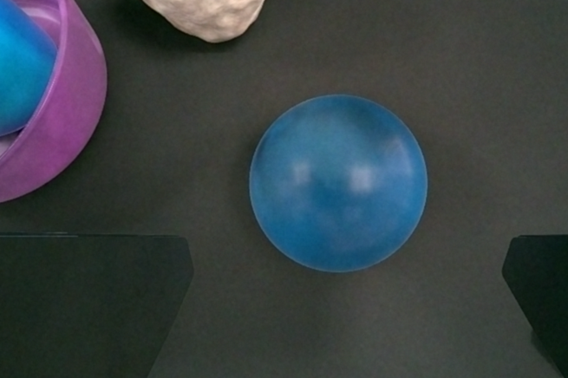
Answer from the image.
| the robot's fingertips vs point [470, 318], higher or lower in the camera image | higher |
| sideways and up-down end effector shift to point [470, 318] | 55 mm to the right, 70 mm down |
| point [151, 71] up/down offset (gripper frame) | 15 mm up |
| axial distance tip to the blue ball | 22 mm |
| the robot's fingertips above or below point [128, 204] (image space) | below |
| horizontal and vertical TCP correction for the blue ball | 2 mm to the right, 10 mm up |
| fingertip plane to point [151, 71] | 105 mm |
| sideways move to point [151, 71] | 89 mm to the left |
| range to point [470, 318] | 145 mm |
